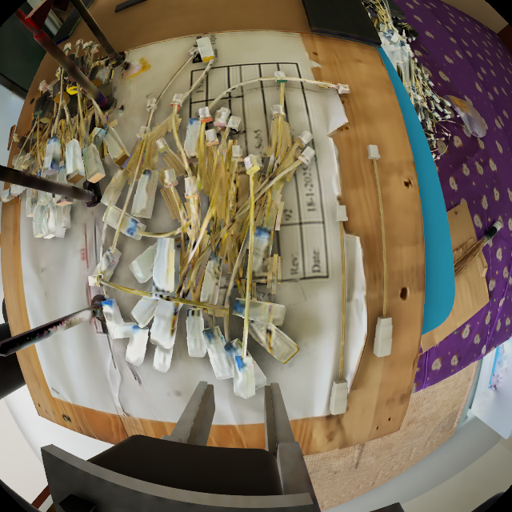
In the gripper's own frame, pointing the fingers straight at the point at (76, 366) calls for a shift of 148 mm to the left and 23 mm down.
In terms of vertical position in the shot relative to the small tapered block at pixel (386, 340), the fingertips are further down.
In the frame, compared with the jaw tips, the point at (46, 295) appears higher.
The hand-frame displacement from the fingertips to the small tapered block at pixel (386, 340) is 98 mm to the right, 16 mm up and 30 mm forward.
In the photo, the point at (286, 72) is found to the right of the gripper.
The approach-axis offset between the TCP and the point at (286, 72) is 40 mm.
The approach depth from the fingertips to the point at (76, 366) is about 40 mm.
